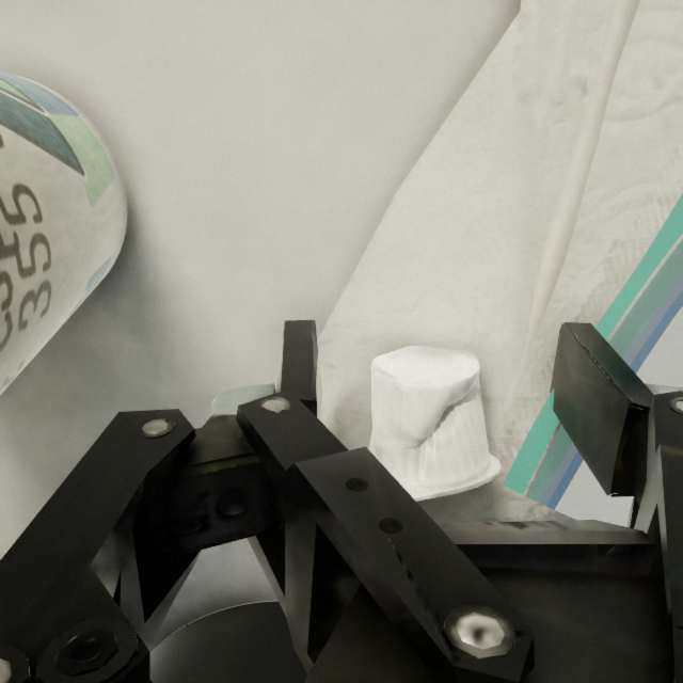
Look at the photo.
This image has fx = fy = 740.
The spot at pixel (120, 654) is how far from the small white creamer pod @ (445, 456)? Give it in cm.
approx 10.1 cm
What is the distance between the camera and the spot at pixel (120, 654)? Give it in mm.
Its depth is about 74 mm.
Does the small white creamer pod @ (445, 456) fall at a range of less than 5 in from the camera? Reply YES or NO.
NO.
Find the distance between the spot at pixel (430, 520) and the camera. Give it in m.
Estimated at 0.089 m.
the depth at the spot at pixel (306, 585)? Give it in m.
I'd say 0.102 m.
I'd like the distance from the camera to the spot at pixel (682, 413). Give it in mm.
122 mm from the camera.
